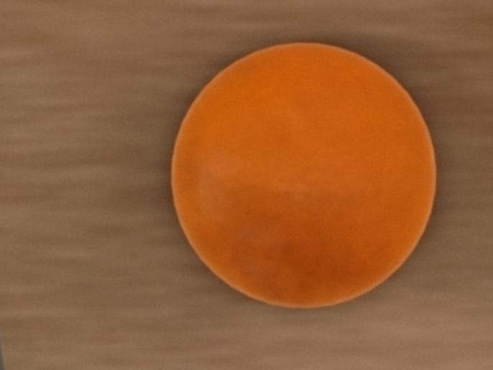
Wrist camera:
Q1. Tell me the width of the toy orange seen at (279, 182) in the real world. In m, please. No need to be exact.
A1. 0.05

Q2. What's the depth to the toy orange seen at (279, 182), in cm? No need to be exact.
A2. 11

